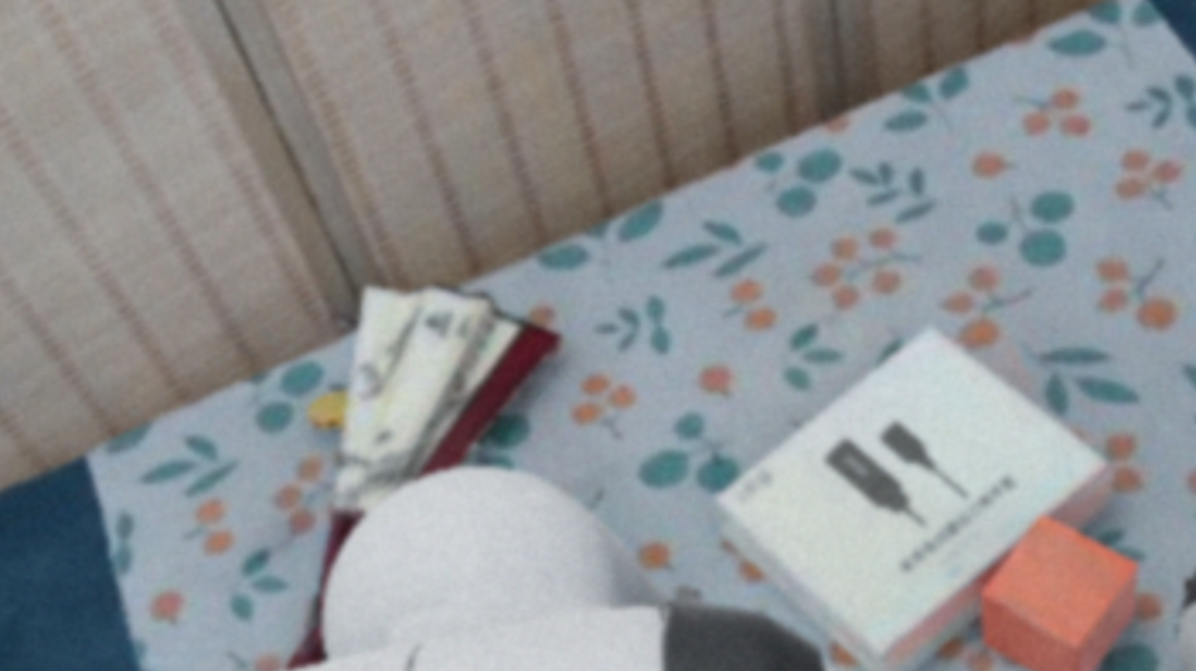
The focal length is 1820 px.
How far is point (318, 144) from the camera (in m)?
1.486
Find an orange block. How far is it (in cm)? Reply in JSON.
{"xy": [1051, 631], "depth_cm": 110.4}
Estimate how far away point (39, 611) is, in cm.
136.7
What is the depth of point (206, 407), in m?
1.435
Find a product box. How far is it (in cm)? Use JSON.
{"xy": [792, 590], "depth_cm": 121.5}
